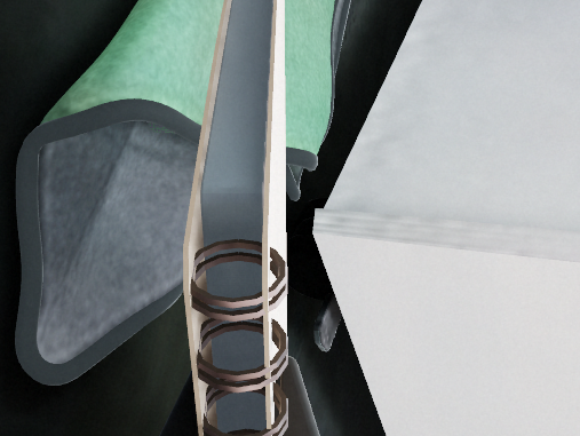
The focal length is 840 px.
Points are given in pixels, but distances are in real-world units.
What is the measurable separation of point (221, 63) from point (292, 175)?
10.10 inches

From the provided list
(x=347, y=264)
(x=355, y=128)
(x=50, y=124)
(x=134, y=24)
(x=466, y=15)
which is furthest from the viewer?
(x=355, y=128)

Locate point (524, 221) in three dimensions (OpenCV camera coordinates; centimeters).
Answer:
(9.7, 0.1, 34.4)

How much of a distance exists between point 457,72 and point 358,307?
129 mm

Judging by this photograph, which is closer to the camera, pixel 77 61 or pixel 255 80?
pixel 255 80

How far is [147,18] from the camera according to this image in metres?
0.276

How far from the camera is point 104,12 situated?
0.288m

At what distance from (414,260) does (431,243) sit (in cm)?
1.4

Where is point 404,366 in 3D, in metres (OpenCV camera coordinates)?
(0.058, 0.076, 0.423)

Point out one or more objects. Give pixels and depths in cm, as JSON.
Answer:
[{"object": "spiral notebook", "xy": [248, 175], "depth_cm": 8.7}]

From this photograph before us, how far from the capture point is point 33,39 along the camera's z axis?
0.259 metres

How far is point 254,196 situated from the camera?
0.086 m

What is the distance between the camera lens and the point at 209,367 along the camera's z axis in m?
0.082

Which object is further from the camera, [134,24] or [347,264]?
[347,264]

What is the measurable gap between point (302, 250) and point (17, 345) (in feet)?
0.571

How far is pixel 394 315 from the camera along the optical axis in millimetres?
392

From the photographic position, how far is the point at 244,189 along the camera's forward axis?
8.6cm

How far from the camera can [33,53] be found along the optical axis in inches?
10.21
